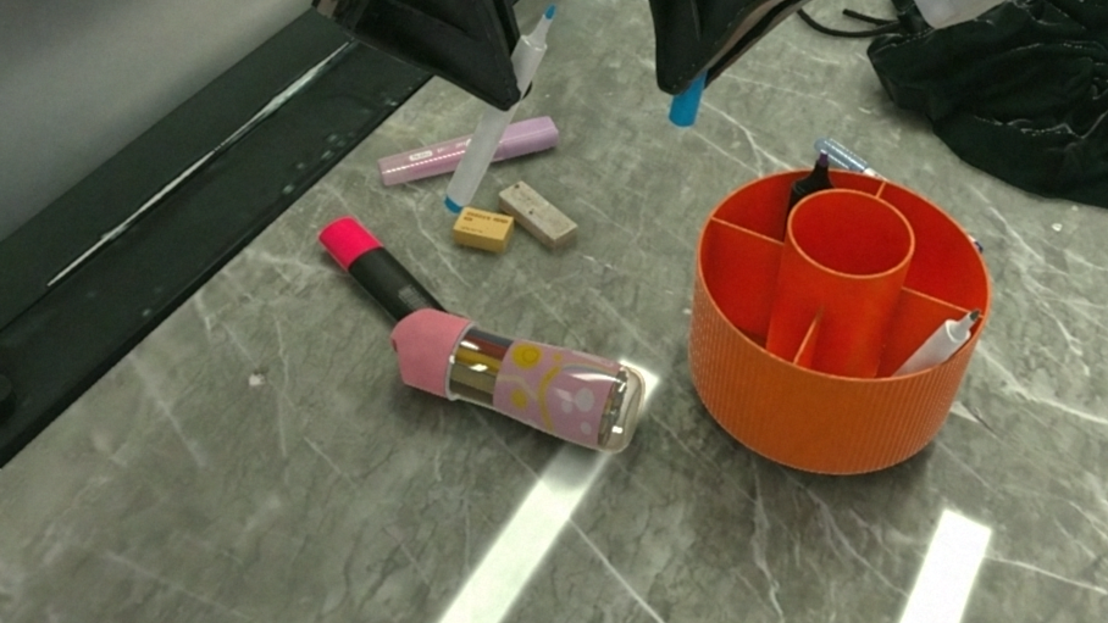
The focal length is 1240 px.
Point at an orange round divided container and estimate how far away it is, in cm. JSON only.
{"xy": [792, 384], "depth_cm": 58.8}
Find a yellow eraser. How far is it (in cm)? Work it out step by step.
Position in the image: (482, 232)
Edges: (455, 223), (511, 236)
Size in the image = sqrt((511 - 455)**2 + (236 - 223)**2) = 57 px
Actual size ~ 3.5 cm
Distance from the camera = focal length * actual size / size in the image = 1240 * 3.5 / 57 = 76.1 cm
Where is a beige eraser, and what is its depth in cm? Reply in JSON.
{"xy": [521, 198], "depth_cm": 77.9}
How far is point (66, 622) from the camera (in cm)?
56.7
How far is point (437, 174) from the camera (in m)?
0.808
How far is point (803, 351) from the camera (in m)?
0.593
